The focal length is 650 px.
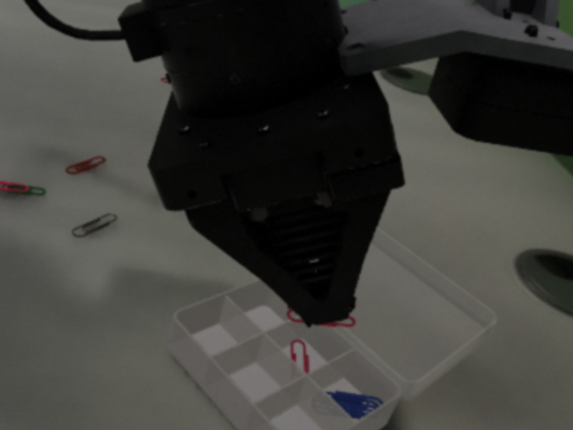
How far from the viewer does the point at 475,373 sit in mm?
300

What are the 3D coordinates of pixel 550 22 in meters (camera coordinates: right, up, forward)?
(0.081, 0.059, 0.204)

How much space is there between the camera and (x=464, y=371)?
0.299 m

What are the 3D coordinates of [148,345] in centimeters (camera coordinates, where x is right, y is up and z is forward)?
(-5.7, -5.4, 26.6)

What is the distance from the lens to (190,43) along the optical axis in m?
0.177

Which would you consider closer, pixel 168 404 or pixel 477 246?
pixel 168 404

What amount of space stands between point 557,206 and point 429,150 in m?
0.098

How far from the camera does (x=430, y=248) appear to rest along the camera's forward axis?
381 mm

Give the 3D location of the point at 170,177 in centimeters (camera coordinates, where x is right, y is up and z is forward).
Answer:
(-3.0, 1.0, 16.8)

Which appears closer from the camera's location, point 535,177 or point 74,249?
point 74,249

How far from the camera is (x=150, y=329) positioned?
0.274 meters

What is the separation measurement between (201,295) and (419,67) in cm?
45.1

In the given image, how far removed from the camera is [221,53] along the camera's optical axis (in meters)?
0.176

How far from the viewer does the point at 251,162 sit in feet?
0.548

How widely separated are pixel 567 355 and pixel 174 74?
24.6 centimetres

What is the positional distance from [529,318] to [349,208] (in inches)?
7.22

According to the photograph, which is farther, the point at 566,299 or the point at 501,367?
the point at 566,299

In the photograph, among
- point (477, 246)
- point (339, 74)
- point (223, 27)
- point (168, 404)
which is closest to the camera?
point (223, 27)

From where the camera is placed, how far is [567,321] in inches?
13.85

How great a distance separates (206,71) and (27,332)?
0.463 feet

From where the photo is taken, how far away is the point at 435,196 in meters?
0.437

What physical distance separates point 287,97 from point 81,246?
0.166 metres

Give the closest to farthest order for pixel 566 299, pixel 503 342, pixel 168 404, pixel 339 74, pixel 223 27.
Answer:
pixel 223 27 < pixel 339 74 < pixel 168 404 < pixel 503 342 < pixel 566 299
